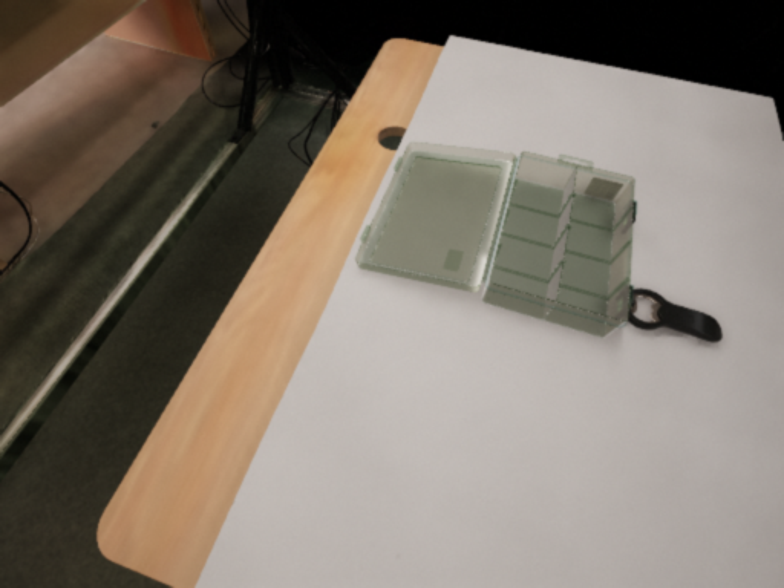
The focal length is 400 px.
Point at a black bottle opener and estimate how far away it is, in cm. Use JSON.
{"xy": [680, 320], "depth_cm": 39.5}
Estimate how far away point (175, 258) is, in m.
1.242
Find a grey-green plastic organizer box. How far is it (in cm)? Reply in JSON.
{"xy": [558, 248], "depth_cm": 43.1}
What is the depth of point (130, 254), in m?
1.242
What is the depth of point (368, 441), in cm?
34.5
